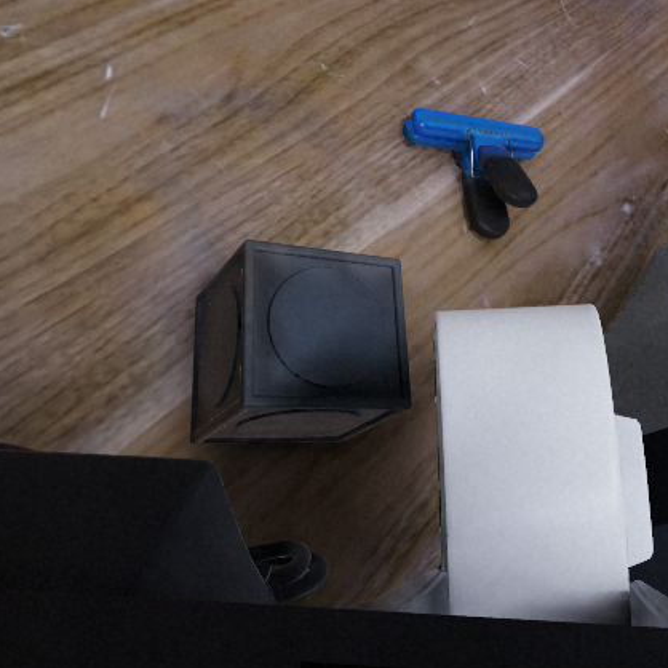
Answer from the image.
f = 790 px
<question>How far is it from the dark grey block at <302, 345> over to the white arched block at <542, 534>?
Options: 22.4 centimetres | 7.7 centimetres | 4.5 centimetres | 13.1 centimetres</question>
<answer>13.1 centimetres</answer>
<question>camera to the white arched block at <542, 534> distance pls
Options: 2.6 centimetres | 7.9 centimetres | 13.8 centimetres | 4.5 centimetres</question>
<answer>13.8 centimetres</answer>
<question>How far from the camera would you say the point at <555, 585> is?
Options: 13.8 centimetres | 27.5 centimetres | 7.0 centimetres</question>
<answer>13.8 centimetres</answer>
<question>Give me the depth of the dark grey block at <302, 345>.
Options: 25.7 centimetres | 272.9 centimetres | 124.2 centimetres | 56.5 centimetres</question>
<answer>25.7 centimetres</answer>
<question>Is the point at <456, 419> nearer the camera than the point at <283, 19>, or is it the reverse?
Options: the point at <456, 419> | the point at <283, 19></question>
<answer>the point at <456, 419></answer>
<question>At what distance from the camera does the point at <85, 115> appear?
Options: 125.6 centimetres | 252.8 centimetres | 31.0 centimetres | 62.4 centimetres</question>
<answer>31.0 centimetres</answer>
<question>Answer this for the image: the point at <69, 87> closer to the camera than the point at <393, 117>?
Options: No | Yes</question>
<answer>Yes</answer>
